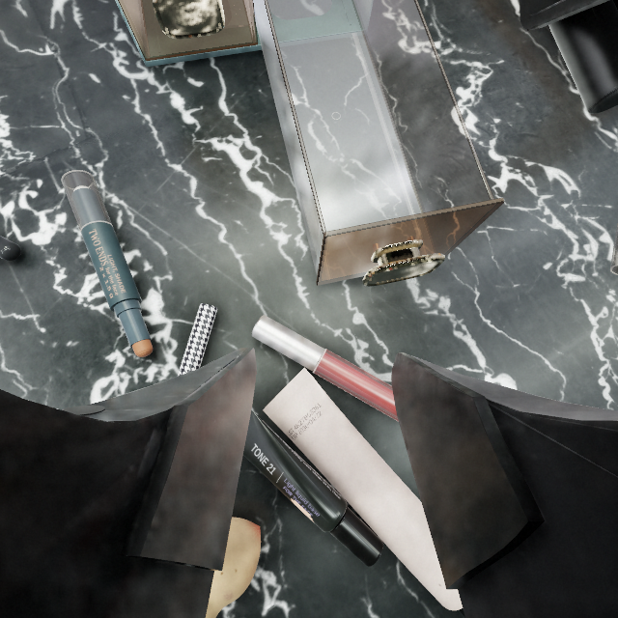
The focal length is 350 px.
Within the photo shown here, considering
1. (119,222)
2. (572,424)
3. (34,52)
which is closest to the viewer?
(572,424)

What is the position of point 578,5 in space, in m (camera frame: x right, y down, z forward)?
(0.074, -0.083, 0.094)

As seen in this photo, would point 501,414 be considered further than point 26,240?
No

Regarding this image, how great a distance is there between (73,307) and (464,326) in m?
0.231

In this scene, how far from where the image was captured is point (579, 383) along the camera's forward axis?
0.201 m

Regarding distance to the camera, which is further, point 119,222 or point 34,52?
point 34,52

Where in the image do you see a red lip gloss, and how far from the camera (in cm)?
(351, 379), 18.2 cm

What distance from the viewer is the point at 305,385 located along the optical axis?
0.181m

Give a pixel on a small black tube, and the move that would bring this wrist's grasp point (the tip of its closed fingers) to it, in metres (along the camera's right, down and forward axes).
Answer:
[293,469], offset (-0.013, 0.066, 0.047)

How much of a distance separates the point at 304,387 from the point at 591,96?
158 mm

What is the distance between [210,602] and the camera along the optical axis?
0.143 metres

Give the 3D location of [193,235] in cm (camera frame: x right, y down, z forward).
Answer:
(-7.2, -4.6, 21.6)

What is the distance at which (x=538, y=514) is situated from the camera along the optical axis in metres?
0.055

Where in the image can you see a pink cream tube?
(407, 526)

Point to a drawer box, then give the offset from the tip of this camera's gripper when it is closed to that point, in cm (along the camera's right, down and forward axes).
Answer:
(361, 161), offset (2.9, -10.8, 10.2)

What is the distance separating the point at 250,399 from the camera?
12.1 cm

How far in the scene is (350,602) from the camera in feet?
0.564

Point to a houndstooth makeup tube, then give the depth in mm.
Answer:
(201, 335), 191 mm

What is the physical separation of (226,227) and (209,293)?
0.143 feet

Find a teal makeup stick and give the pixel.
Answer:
(110, 255)

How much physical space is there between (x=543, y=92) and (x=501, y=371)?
0.207 metres

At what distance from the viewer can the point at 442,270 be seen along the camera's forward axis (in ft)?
0.705

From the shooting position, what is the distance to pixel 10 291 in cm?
20.4
